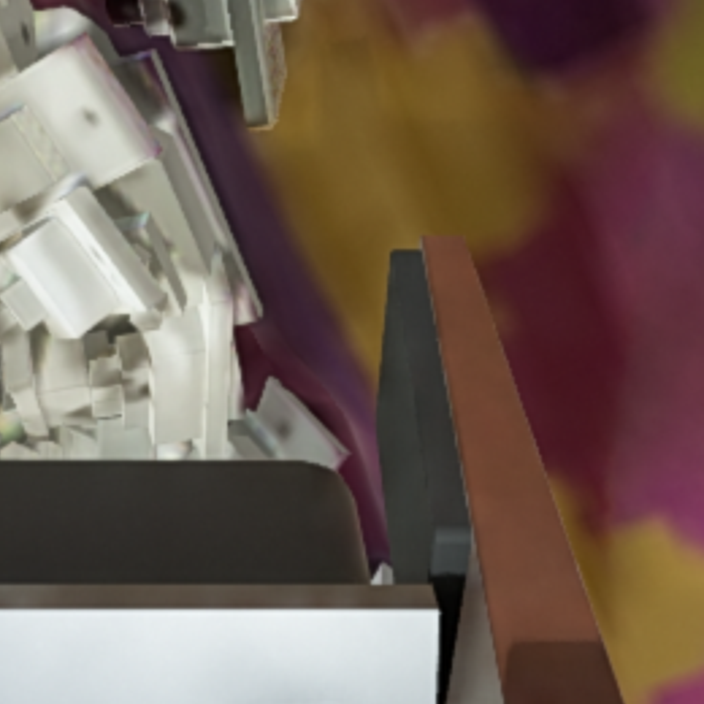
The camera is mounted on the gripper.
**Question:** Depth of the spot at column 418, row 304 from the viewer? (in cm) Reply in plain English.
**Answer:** It's 13.3 centimetres away.

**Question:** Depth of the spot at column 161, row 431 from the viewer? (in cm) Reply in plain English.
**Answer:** The depth is 26.4 centimetres.

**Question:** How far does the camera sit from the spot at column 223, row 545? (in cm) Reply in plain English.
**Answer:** Looks like 6.4 centimetres.

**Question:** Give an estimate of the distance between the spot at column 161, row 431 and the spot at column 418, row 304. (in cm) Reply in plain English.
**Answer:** Straight line: 13.9 centimetres.

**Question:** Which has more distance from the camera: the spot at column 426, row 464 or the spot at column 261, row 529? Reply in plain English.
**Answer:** My answer is the spot at column 426, row 464.

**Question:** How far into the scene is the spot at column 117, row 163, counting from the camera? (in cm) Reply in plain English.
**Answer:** The depth is 22.3 centimetres.

